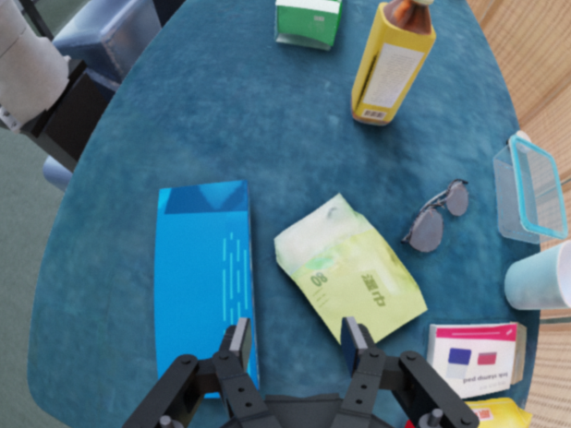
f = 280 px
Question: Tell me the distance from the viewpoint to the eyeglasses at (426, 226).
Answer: 29.3 centimetres

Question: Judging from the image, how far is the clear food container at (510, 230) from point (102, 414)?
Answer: 55.9 centimetres

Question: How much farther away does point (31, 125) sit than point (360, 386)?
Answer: 22.9 centimetres

